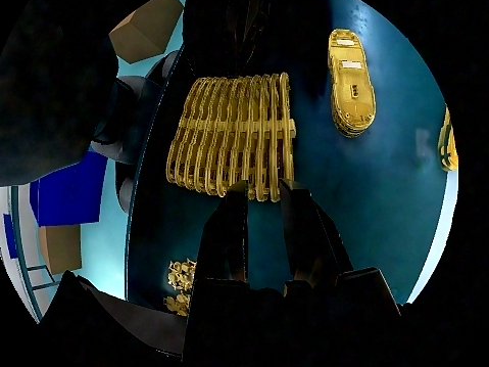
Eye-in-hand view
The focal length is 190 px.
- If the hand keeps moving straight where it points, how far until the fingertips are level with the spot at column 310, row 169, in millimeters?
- 38 mm
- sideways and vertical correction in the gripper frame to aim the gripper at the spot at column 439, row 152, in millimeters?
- Right 159 mm, up 12 mm
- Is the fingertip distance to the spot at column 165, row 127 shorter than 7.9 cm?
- No
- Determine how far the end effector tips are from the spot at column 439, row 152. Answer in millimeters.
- 160 mm
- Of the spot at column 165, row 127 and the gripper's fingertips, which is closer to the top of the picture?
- The spot at column 165, row 127
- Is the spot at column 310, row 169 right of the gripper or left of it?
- Right
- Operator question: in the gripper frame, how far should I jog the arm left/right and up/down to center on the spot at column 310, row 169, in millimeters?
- Right 39 mm, down 13 mm
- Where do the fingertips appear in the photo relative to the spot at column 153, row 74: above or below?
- Below
